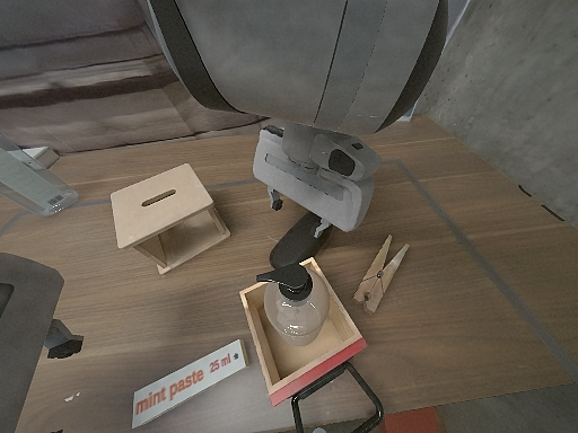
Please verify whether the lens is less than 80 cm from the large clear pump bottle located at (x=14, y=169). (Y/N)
Y
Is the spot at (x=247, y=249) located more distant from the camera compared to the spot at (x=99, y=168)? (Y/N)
N
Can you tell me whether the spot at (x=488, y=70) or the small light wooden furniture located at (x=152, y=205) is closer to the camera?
the small light wooden furniture located at (x=152, y=205)
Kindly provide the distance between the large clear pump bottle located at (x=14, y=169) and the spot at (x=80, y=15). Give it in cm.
approximately 34.7 cm
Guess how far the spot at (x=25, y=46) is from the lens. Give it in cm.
approximately 39.8 cm
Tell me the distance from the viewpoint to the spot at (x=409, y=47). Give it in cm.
approximately 9.7 cm
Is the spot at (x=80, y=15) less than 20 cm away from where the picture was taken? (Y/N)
N
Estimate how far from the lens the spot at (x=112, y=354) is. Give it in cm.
approximately 28.9 cm
